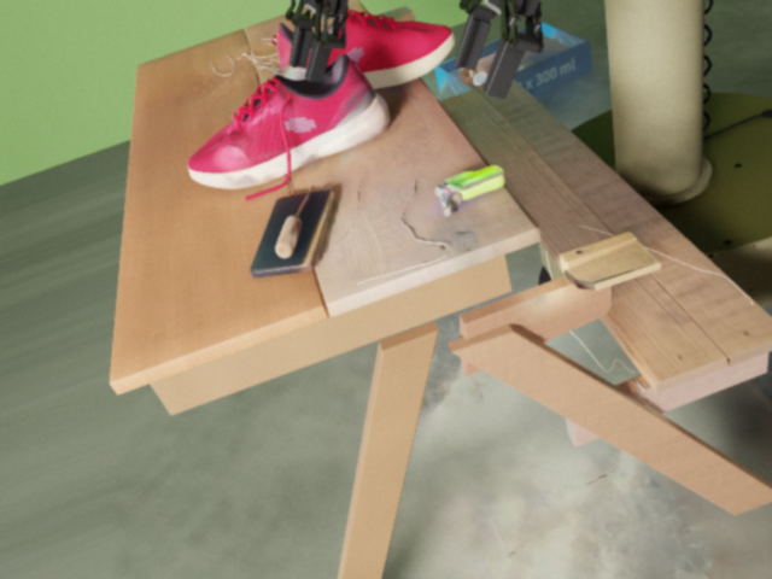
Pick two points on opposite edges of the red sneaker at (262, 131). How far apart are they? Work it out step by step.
Real size ≈ 27.8 cm
Edges: (188, 162), (372, 86)
Size in pixels = sqrt((372 - 188)^2 + (162 - 86)^2) = 199 px
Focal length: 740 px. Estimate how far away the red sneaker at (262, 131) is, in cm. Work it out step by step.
Depth = focal length * real size / size in pixels = 740 * 27.8 / 199 = 103.4 cm
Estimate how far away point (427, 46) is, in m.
1.16
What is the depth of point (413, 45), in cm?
115.4
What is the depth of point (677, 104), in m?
1.28
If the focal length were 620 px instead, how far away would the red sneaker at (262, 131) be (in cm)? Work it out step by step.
Depth = focal length * real size / size in pixels = 620 * 27.8 / 199 = 86.6 cm
